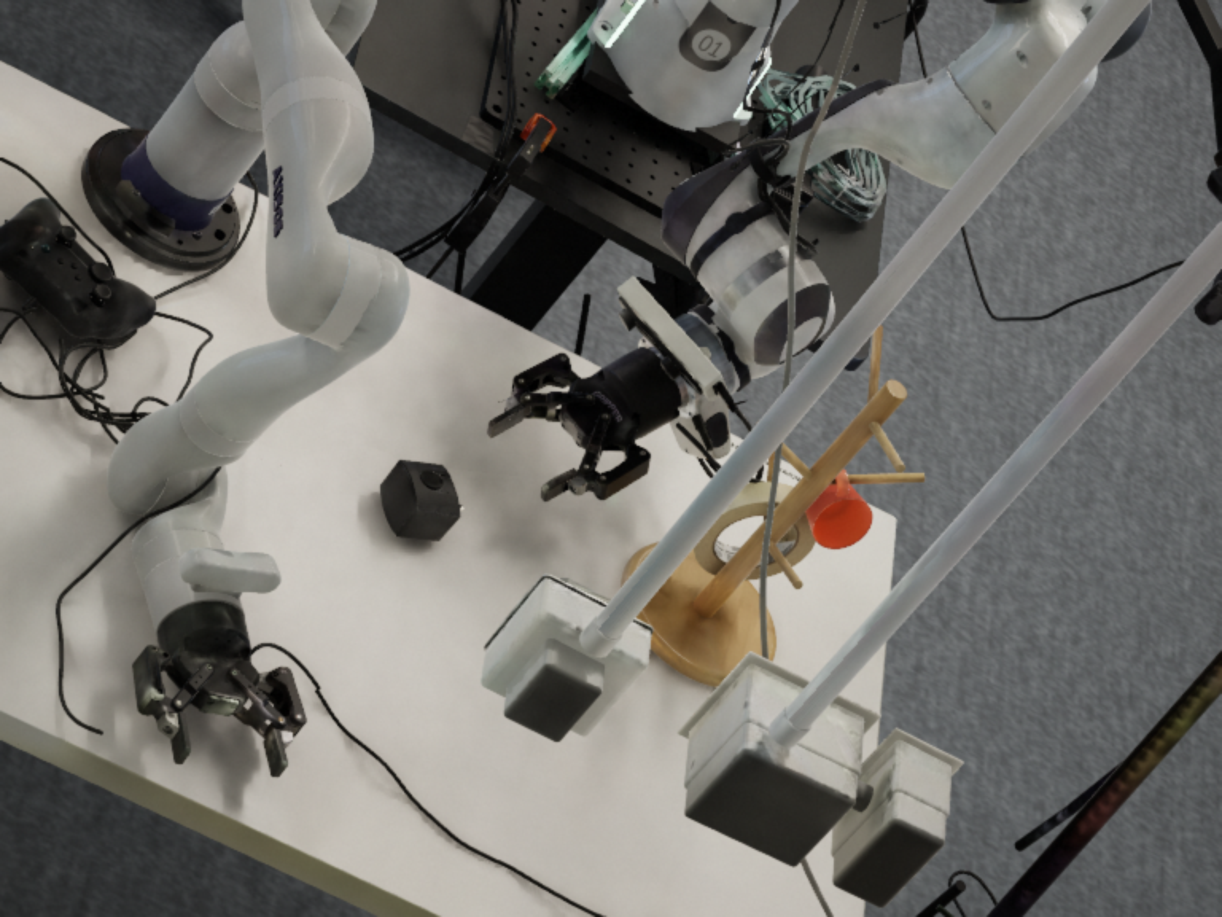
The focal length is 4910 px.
Query: In this image, is the travel adapter narrower than 0.051 m? Return a boolean.
Result: False
Query: Depth estimate for the black game controller, please.
Result: 4.37 m
Query: Tell me the distance from the viewpoint to the red cup.
Result: 4.52 m
